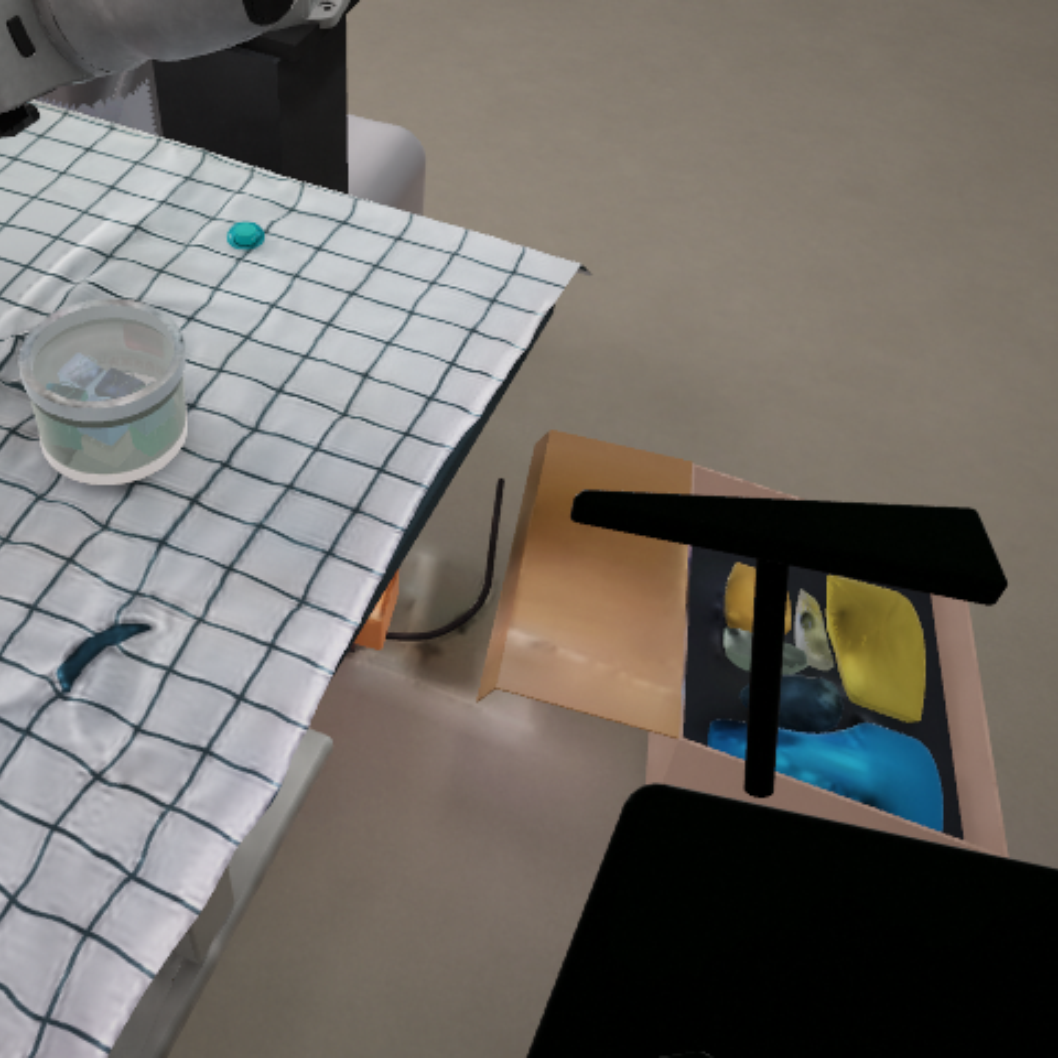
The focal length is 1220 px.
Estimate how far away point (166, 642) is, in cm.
70.8
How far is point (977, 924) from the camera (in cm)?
89.0
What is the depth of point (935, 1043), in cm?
83.6
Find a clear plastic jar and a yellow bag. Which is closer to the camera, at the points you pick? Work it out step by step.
Clear plastic jar: at (157, 435), depth ≈ 77.4 cm
Yellow bag: at (869, 616), depth ≈ 139.9 cm
Compare the depths: 77.4 < 139.9
Closer to the camera: clear plastic jar
